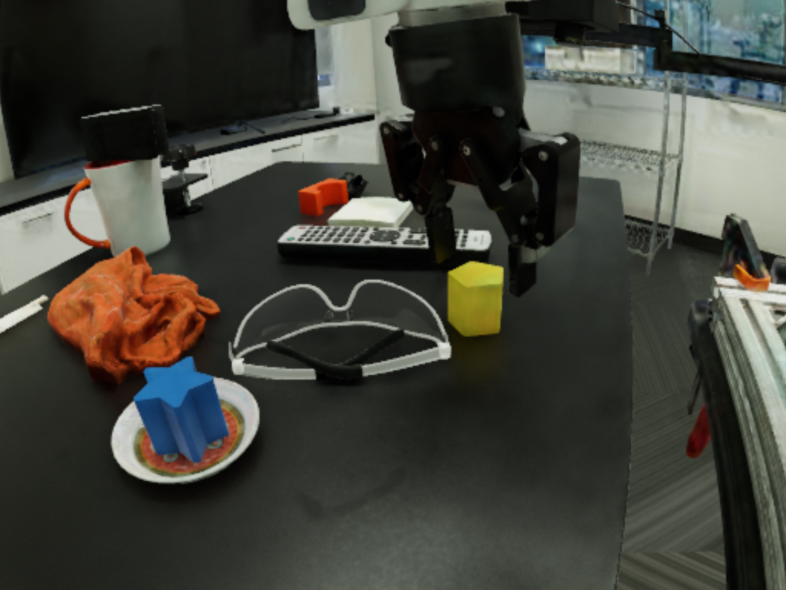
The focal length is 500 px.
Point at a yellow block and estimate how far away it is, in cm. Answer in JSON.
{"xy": [476, 303], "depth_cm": 32.5}
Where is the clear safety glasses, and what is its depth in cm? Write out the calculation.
Location: (379, 312)
Edge pixels: (236, 337), (441, 323)
Span in the image = sqrt((441 - 236)^2 + (337 - 323)^2) = 205 px
True span: about 14.0 cm
Depth = focal length * true span / span in the image = 500 * 14.0 / 205 = 34.1 cm
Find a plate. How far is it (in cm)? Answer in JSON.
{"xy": [246, 415], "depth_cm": 26.6}
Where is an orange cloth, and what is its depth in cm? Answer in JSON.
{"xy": [115, 301], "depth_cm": 34.9}
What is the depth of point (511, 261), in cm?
29.0
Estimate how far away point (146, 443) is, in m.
0.250
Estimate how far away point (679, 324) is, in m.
1.702
